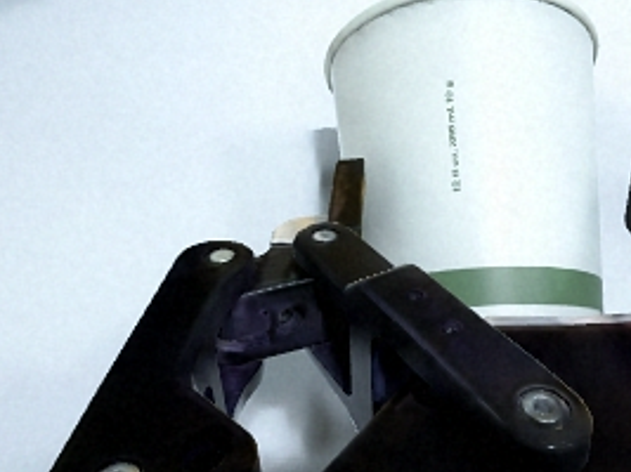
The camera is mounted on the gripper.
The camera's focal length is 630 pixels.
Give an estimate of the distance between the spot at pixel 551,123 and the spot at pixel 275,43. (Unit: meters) 0.143 m
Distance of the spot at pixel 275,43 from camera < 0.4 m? yes
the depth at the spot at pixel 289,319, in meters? 0.123 m
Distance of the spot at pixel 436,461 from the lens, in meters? 0.078 m
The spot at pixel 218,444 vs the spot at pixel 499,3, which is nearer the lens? the spot at pixel 218,444
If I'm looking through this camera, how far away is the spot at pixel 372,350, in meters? 0.101 m
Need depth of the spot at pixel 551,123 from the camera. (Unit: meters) 0.153 m
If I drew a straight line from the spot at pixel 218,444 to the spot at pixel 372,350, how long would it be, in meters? 0.028 m
